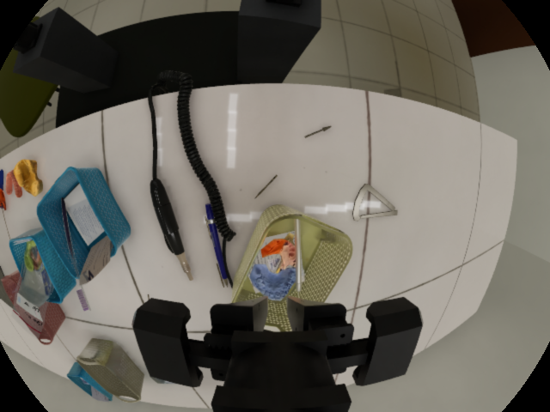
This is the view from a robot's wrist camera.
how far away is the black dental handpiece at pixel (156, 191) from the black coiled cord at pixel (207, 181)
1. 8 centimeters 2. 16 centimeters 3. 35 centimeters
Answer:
1
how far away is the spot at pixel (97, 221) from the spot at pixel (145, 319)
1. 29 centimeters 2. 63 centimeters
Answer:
1
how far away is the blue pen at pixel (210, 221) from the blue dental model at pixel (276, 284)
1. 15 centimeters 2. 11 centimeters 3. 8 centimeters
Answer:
1
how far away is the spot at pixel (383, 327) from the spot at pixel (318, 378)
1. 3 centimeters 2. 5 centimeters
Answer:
2
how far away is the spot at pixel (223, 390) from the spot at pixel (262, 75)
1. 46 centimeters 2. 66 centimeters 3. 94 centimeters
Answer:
2
